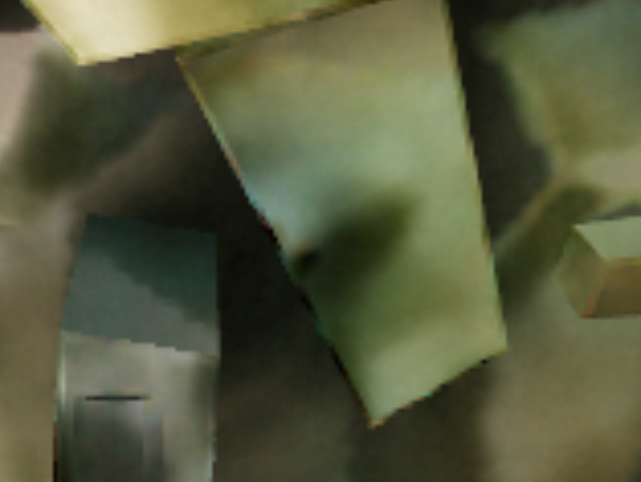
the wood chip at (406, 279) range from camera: 4.5 in
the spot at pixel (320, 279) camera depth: 4.5 in
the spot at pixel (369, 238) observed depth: 4.5 in
